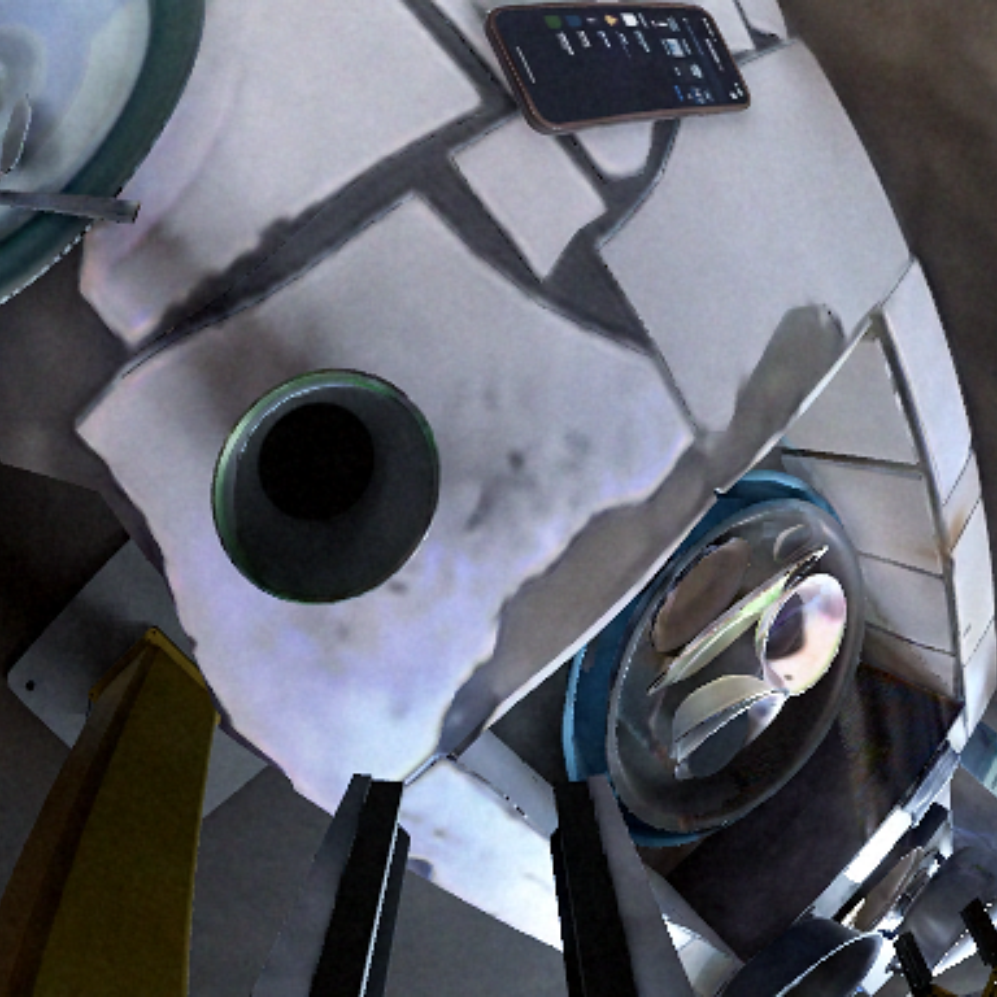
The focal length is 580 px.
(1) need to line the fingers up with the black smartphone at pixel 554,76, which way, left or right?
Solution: Right.
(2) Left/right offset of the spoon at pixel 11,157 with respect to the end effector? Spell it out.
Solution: Left two hundred fifteen millimetres.
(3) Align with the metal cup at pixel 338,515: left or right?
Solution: Left.
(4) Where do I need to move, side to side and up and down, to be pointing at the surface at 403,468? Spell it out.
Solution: Left twenty-seven millimetres, up seventy millimetres.
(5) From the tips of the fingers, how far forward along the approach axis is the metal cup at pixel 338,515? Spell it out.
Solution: One hundred thirty-six millimetres.
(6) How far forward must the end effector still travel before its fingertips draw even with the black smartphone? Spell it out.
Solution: One hundred seventy-four millimetres.
